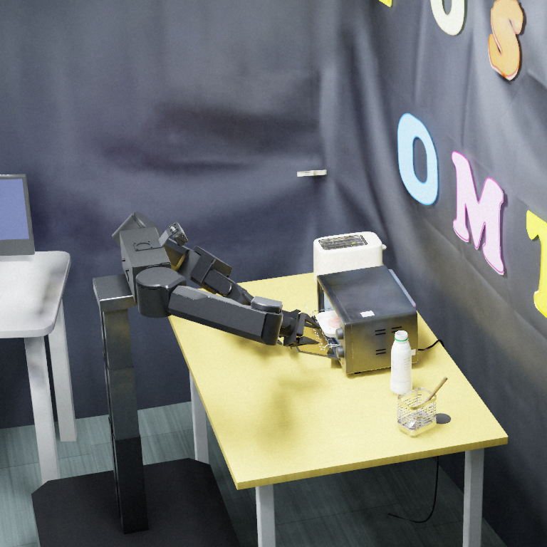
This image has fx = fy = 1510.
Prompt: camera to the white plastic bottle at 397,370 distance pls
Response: About 4.47 m

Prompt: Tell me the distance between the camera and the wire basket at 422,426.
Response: About 4.30 m

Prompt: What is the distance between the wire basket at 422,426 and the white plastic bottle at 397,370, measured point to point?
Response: About 0.24 m

